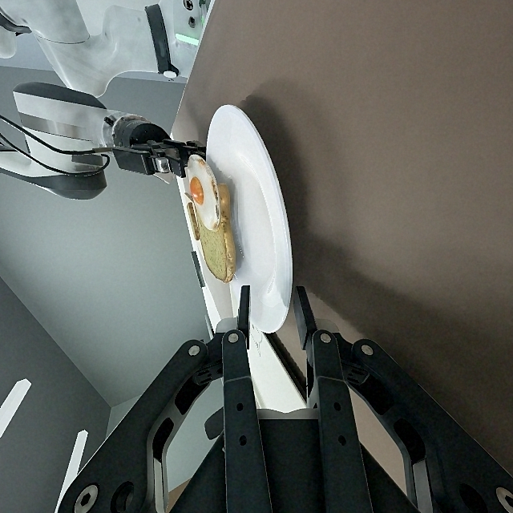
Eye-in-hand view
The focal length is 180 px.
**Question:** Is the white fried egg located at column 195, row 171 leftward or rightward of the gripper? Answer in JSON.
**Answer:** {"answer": "left"}

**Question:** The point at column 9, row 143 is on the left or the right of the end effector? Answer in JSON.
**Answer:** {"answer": "left"}

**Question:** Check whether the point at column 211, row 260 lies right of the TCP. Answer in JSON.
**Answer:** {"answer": false}

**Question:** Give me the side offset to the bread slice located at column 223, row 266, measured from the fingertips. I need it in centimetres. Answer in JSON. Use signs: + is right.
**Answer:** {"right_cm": -6.0}

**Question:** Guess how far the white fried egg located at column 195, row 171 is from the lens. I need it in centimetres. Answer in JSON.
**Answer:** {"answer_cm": 24.4}

